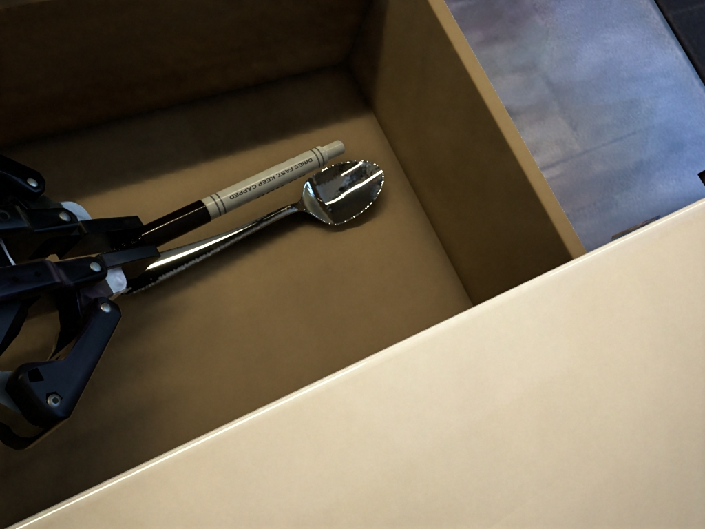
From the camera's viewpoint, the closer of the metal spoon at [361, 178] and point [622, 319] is point [622, 319].
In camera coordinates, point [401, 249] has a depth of 364mm.
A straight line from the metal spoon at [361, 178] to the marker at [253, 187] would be 80mm long.
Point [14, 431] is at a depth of 197mm.
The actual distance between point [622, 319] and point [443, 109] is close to 176mm.
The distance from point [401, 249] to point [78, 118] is 202mm.
